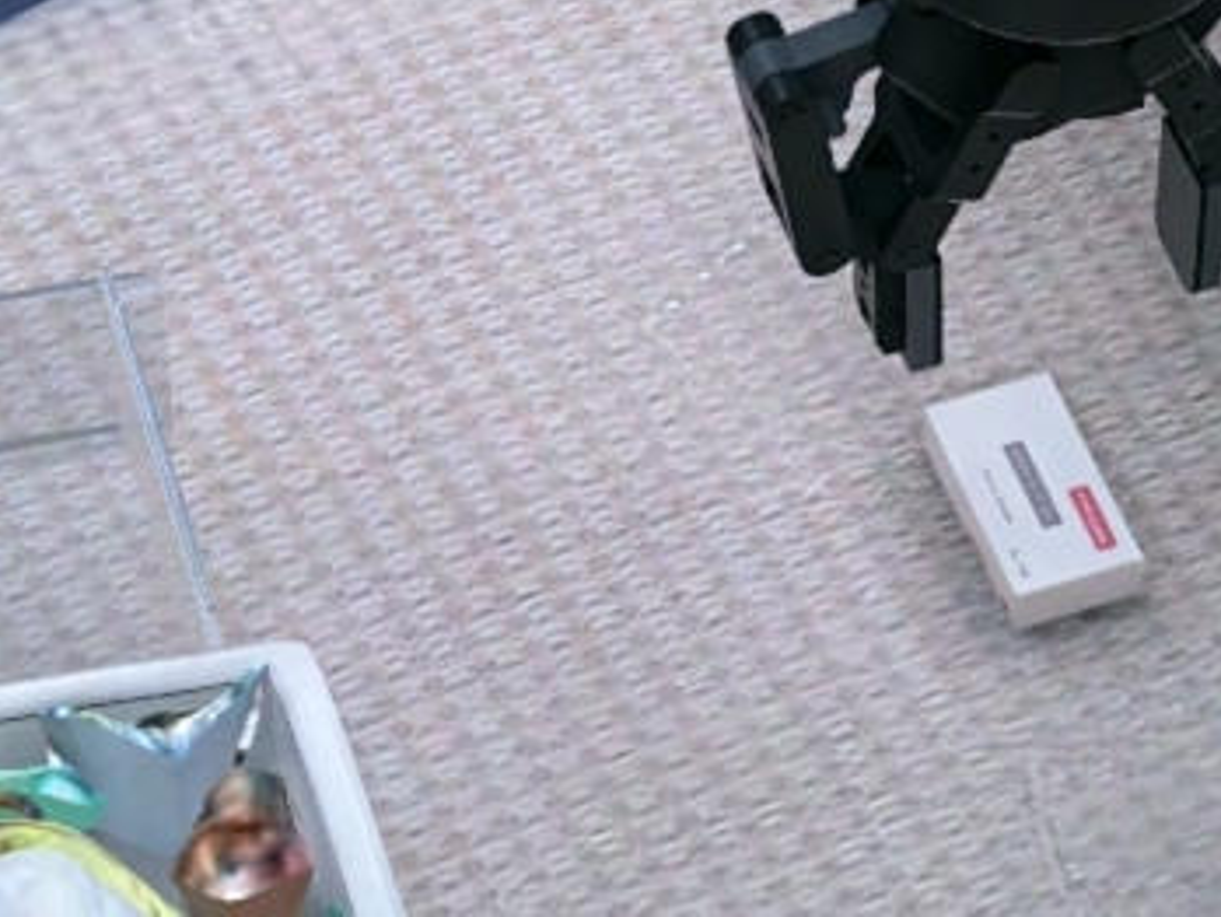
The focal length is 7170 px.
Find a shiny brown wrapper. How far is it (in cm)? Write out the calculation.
Pixel: (243, 866)
Endpoints: (182, 843), (310, 843)
Span in the image = 310 - 182 = 128 px
True span ≈ 2.3 cm
Distance = focal length · true span / span in the image = 7170 · 2.3 / 128 = 128.8 cm
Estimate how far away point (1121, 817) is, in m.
1.534
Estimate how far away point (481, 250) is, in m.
1.642
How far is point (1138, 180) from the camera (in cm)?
165.1
